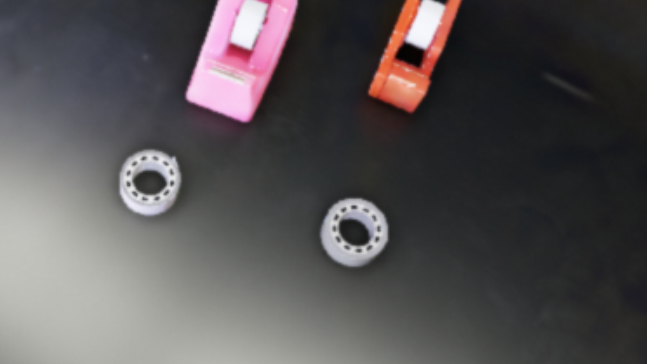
Question: 20 mm wide hole, the tape roll at (346, 206) pass or not
Answer yes or no.
Answer: no

